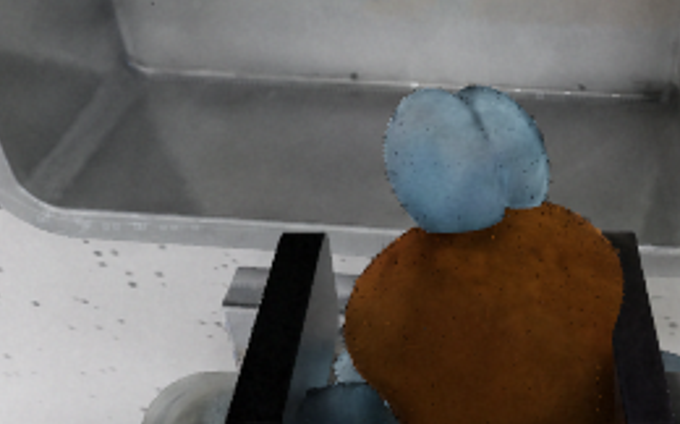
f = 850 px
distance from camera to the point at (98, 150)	31.9 cm.
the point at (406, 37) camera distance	30.5 cm.
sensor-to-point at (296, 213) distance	28.7 cm.
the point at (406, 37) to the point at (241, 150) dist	7.1 cm.
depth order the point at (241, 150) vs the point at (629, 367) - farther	The point at (241, 150).
